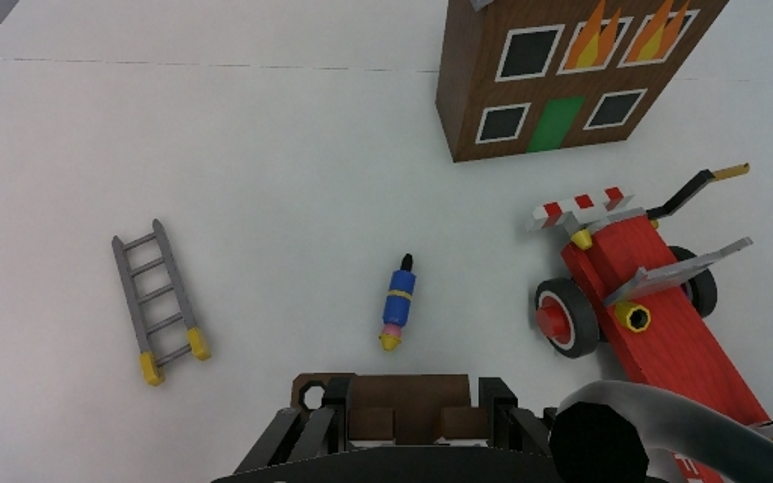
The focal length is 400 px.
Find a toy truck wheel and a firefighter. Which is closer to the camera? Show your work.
Toy truck wheel: pixel (566, 307), depth ≈ 22.7 cm
Firefighter: pixel (396, 311), depth ≈ 25.5 cm
Depths: 22.7 < 25.5
Answer: toy truck wheel
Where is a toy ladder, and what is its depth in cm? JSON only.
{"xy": [145, 344], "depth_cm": 25.2}
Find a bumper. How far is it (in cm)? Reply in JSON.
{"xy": [609, 199], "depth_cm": 26.1}
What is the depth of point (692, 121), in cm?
35.4
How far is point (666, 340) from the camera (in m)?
0.217
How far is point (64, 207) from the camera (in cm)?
31.4
